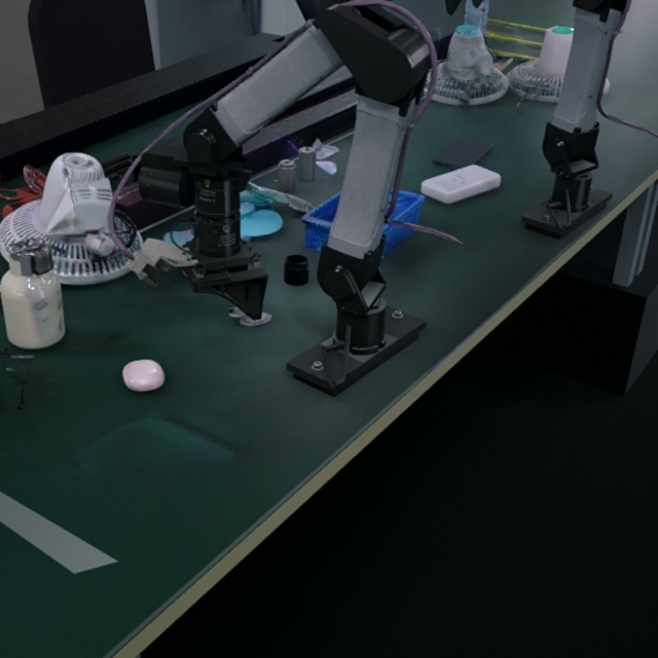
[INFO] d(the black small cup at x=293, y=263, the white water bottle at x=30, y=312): 39 centimeters
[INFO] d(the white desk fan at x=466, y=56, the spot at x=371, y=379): 125 centimeters
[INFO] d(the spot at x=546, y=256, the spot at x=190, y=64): 112 centimeters
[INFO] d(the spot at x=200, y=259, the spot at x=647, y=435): 157 centimeters
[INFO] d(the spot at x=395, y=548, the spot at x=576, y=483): 50 centimeters
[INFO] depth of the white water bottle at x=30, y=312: 122 centimeters
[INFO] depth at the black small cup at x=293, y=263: 142 centimeters
